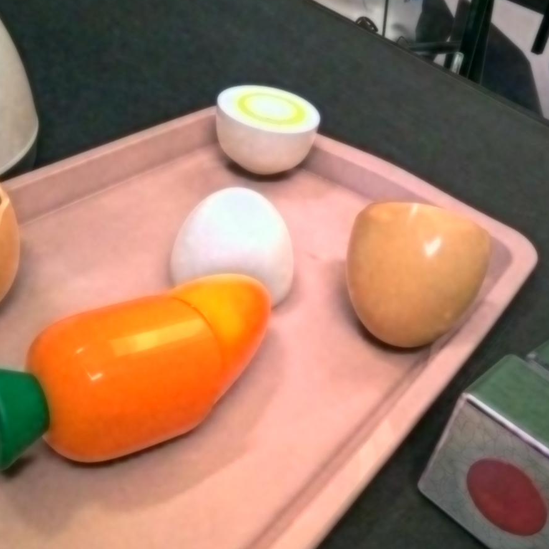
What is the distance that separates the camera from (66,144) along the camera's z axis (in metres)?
0.28

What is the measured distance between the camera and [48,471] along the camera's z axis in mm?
155

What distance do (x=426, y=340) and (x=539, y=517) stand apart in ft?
0.21

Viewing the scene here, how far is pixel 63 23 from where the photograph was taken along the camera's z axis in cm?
37.9

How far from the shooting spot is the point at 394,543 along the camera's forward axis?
154 millimetres

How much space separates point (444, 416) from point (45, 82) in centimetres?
23.6

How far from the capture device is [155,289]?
0.688 feet

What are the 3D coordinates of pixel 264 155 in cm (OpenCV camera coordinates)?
(-0.3, -4.4, 25.5)

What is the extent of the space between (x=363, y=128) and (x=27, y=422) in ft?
0.77

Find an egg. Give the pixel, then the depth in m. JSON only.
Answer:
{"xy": [258, 127], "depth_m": 0.249}

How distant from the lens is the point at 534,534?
0.14 meters

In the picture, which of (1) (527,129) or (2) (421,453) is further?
(1) (527,129)

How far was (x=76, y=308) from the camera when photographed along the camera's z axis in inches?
7.79

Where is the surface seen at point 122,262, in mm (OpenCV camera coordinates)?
(-48, -4, 218)

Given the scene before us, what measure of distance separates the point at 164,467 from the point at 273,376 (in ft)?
0.14

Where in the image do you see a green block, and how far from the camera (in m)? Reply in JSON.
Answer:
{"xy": [516, 436], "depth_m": 0.137}

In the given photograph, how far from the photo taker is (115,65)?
0.35 meters

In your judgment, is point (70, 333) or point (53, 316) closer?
point (70, 333)

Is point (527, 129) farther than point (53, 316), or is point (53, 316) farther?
point (527, 129)
